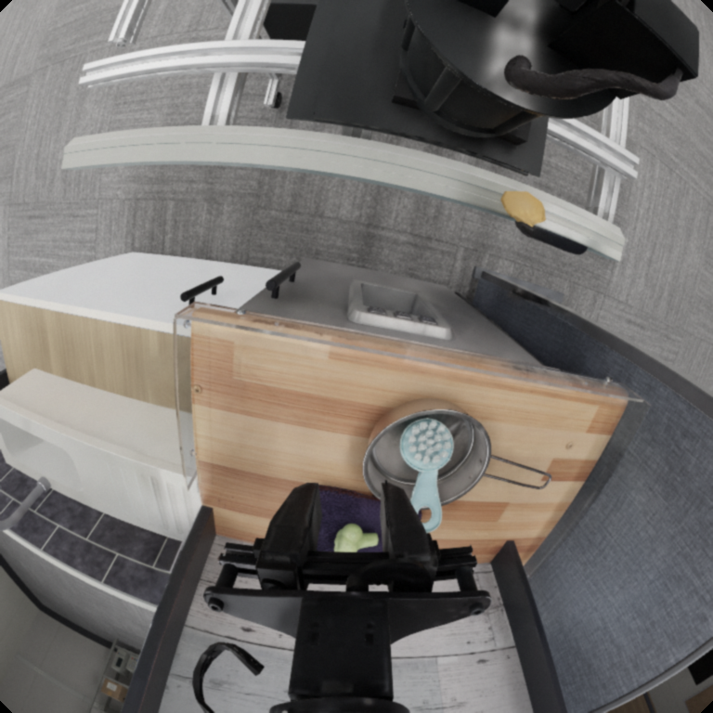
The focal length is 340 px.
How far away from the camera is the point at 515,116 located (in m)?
0.13

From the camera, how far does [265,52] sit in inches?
6.33

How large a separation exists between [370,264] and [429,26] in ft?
2.37

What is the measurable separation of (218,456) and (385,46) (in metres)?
0.34

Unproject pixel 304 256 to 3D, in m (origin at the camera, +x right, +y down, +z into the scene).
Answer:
(-0.126, -0.240, 0.791)

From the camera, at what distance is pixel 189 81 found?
60.0cm

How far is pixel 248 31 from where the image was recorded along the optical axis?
0.530 ft

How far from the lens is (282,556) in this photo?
0.10 metres

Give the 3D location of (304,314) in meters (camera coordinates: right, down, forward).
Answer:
(-0.052, -0.043, 0.342)

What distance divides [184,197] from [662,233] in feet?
4.64

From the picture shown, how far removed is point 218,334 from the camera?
23.5cm

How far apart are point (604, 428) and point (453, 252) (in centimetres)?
61.0

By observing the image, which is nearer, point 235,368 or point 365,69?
point 365,69

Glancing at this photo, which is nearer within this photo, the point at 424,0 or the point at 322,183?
the point at 424,0

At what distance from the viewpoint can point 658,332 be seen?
0.86m

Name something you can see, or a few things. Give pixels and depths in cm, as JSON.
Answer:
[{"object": "green toy broccoli", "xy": [350, 542], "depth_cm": 27.6}, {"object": "light blue brush", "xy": [416, 444], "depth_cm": 24.7}]

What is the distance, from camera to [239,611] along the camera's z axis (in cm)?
9.3
